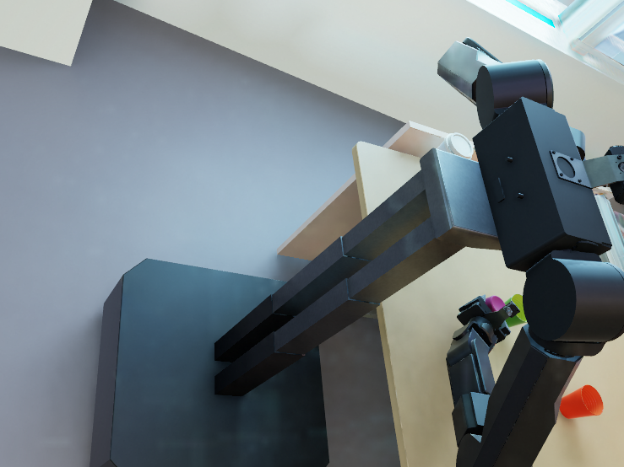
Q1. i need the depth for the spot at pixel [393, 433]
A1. About 2.21 metres.

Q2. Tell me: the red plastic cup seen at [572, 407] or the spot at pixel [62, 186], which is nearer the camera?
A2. The red plastic cup seen at [572, 407].

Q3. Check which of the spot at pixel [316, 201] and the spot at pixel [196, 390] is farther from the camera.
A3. The spot at pixel [316, 201].

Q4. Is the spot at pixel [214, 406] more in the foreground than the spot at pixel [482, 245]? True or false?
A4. False.

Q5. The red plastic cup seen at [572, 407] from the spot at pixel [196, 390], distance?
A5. About 0.96 metres.

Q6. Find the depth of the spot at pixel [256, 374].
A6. About 1.54 metres.

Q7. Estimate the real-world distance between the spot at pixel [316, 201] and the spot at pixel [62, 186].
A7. About 0.98 metres.

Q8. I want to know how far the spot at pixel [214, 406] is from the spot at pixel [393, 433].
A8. About 0.82 metres.

